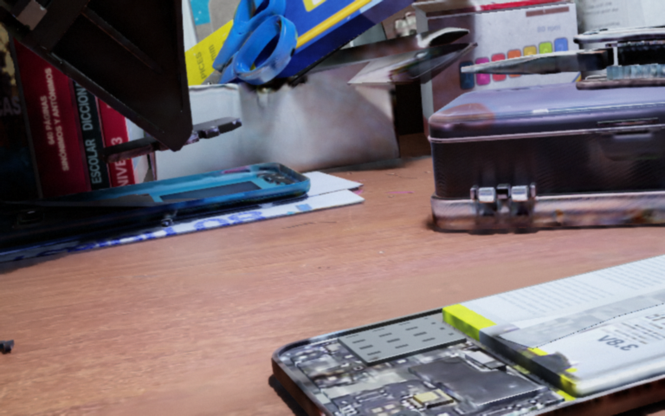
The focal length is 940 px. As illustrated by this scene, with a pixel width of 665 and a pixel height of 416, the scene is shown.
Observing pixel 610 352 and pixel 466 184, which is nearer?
pixel 610 352

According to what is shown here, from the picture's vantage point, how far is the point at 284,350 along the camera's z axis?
244mm

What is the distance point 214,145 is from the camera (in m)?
0.515

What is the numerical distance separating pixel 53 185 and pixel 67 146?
0.074 feet

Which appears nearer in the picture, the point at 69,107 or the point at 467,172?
the point at 467,172

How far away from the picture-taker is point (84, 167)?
509mm

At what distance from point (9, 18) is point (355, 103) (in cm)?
21.3

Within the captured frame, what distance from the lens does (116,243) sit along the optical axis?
409mm

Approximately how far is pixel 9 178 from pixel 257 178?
13.2cm

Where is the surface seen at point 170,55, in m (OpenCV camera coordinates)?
(-0.067, -0.063, 0.387)

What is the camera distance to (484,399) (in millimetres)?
197

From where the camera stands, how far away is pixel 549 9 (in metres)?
0.539

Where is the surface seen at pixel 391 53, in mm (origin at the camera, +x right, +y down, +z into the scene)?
(33, -85, 515)

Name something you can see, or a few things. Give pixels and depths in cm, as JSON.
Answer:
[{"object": "silver folding multitool pliers", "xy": [634, 57], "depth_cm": 37.3}, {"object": "teal phone back cover", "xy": [224, 192], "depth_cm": 48.1}, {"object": "blue scissors", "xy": [262, 25], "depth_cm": 49.1}, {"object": "tool box", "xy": [529, 131], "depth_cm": 34.8}]

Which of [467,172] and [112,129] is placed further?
[112,129]

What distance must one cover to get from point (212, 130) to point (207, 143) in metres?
0.101

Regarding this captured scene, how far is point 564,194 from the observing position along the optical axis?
348 mm

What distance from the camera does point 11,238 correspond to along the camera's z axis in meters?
0.411
